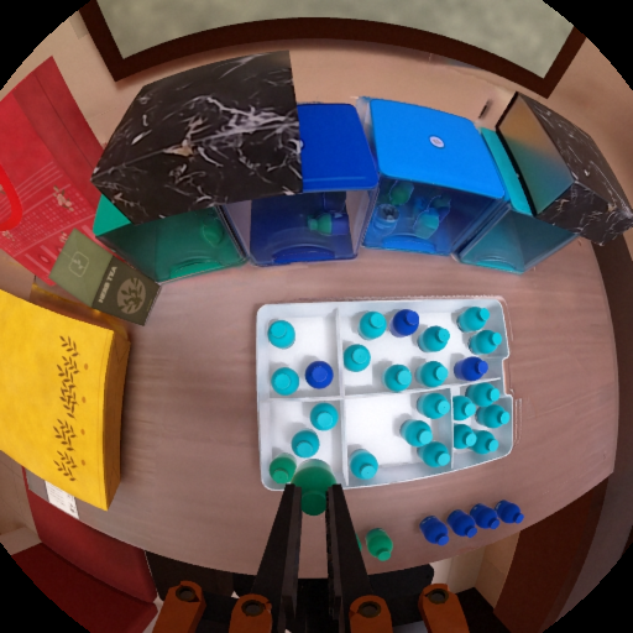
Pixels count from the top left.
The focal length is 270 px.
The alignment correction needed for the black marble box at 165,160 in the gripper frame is 84 millimetres left and 178 millimetres up.
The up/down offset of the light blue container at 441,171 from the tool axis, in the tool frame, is 208 millimetres up.
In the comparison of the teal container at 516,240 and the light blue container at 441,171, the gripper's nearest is the light blue container.
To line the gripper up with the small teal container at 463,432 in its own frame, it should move 139 millimetres right and 19 millimetres down.
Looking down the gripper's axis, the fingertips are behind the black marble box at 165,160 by 10 millimetres.
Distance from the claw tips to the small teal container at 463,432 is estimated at 174 millimetres.
